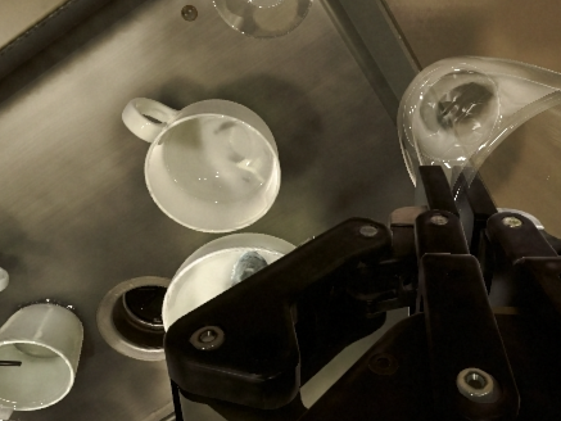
Depth to the white cup at [216, 176], please. Use mm.
Answer: 480
What's the depth to point [295, 216]? Use mm.
Answer: 541
How far back from the lens is point [412, 367]? Use mm.
Answer: 83
Work out how far point [86, 388] is from the camera's viewpoint. Use mm.
Answer: 637
camera to point [440, 175] distance pls
Use mm.
Answer: 152
Point [493, 229] or point [524, 367]: which one is farther away from the camera?
Answer: point [493, 229]
From where this photo was taken, how far away is point [406, 245]? Use mm.
Answer: 122
